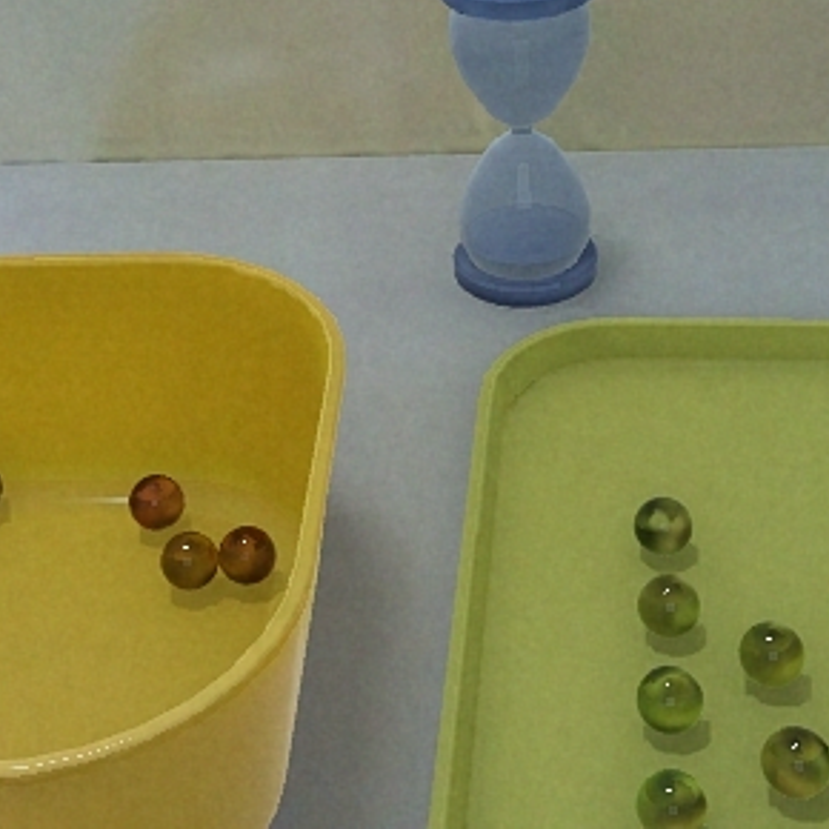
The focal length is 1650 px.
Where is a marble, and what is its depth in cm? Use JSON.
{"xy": [664, 707], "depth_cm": 31.4}
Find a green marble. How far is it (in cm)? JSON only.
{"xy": [784, 658], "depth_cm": 32.2}
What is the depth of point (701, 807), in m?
0.294
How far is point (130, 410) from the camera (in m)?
0.393
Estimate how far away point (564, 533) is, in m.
0.376
